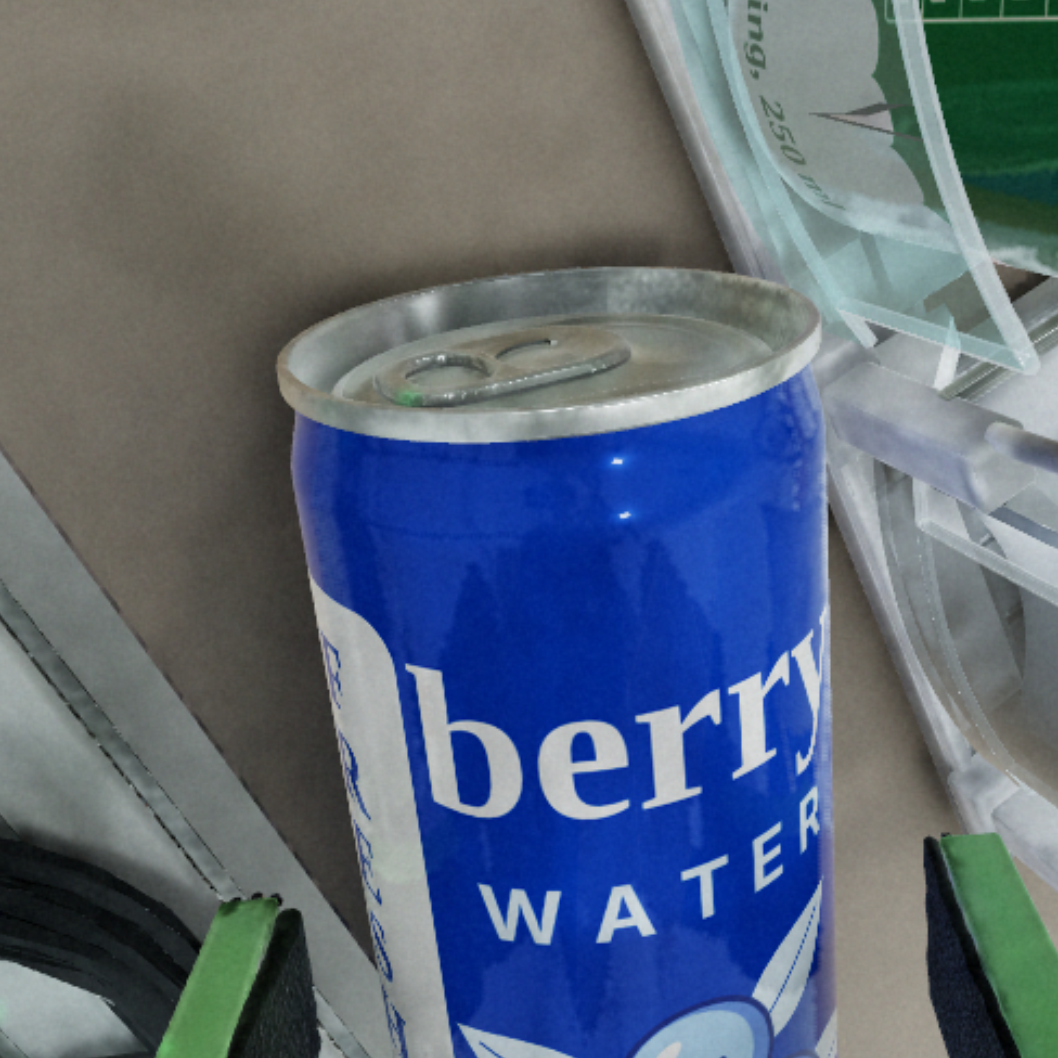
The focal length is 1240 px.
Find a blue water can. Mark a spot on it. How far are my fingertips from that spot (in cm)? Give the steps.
Where the fingertips would meet: at (618, 895), depth ≈ 15.1 cm
Blue water can: at (553, 699), depth ≈ 10.4 cm
Forward = object depth − fingertip depth = 10.4 − 15.1 = -4.7 cm
Right of the fingertips ≈ -0.5 cm
Down from the fingertips ≈ -3.4 cm
Total distance = √(forward² + right² + down²) = √((-4.7)² + (-0.5)² + (-3.4)²) = 5.8 cm
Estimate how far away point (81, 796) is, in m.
0.28
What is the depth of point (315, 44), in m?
0.13
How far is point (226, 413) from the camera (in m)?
0.14
